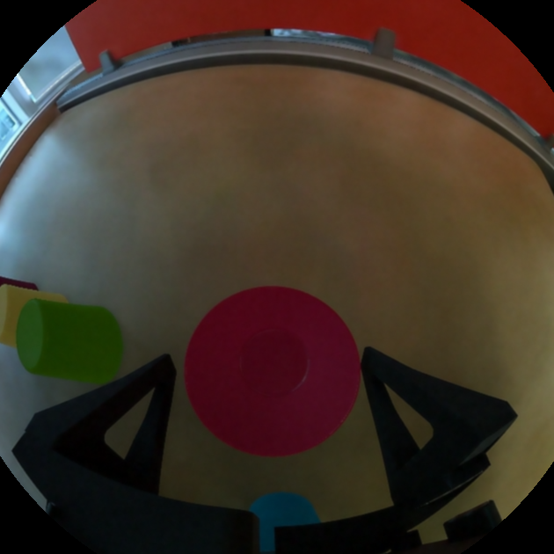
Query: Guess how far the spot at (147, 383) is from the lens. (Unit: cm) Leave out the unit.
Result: 7.8
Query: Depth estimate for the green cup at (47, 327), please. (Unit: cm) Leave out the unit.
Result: 9.5
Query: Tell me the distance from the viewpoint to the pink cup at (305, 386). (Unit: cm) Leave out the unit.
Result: 15.4
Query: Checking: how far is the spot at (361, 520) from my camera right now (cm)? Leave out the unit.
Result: 4.2
